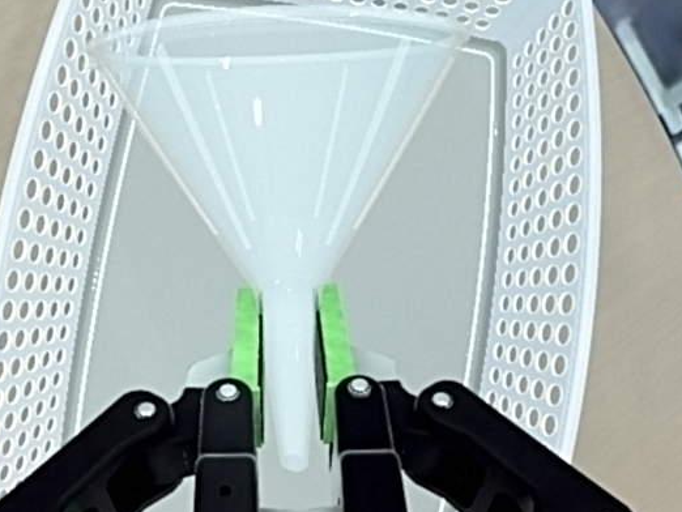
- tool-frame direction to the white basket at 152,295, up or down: down
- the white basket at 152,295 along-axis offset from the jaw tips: 7cm
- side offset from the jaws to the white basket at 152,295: 6cm to the left
